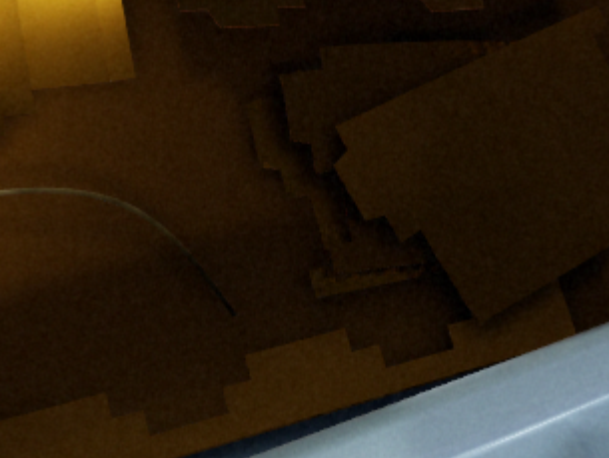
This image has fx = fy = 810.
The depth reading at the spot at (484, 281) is 11.3 inches.
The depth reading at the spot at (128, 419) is 9.7 inches.
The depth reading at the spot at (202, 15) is 11.6 inches.
